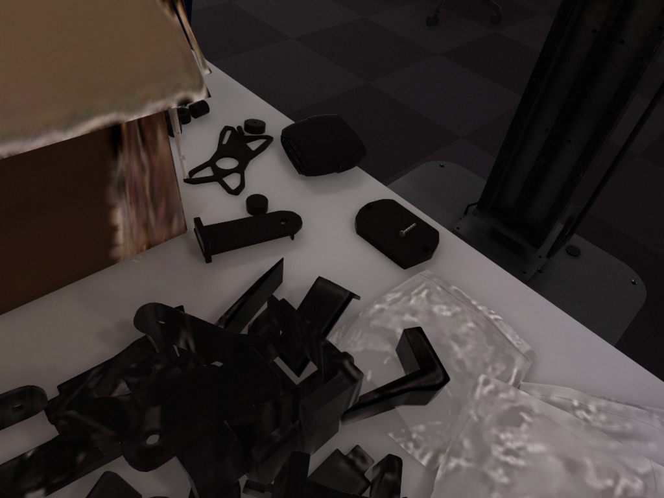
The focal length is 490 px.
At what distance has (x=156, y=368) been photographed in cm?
29.8

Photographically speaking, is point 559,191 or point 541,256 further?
point 541,256

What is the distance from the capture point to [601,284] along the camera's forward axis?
2.988 feet

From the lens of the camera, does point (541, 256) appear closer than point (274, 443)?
No

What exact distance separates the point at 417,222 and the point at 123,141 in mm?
253

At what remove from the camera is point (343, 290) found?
1.146ft

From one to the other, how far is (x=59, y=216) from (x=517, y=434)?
0.330 meters

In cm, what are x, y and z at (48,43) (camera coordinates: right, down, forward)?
(-11.9, -8.6, 20.6)

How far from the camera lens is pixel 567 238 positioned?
2.991 feet

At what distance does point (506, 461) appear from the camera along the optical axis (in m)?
0.295

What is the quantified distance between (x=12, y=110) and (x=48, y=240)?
6.17 inches

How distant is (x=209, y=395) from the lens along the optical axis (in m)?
0.276

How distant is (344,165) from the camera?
1.567 ft

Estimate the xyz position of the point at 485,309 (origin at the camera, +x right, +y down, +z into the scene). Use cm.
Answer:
(12.0, 4.8, 38.5)

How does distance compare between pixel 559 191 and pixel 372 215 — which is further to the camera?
pixel 559 191

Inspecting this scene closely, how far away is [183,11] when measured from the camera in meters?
0.235

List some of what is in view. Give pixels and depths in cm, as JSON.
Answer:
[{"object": "black angled bracket", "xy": [217, 244], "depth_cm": 39.8}, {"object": "heaped bracket", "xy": [348, 384], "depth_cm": 26.3}]

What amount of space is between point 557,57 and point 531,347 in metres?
0.548
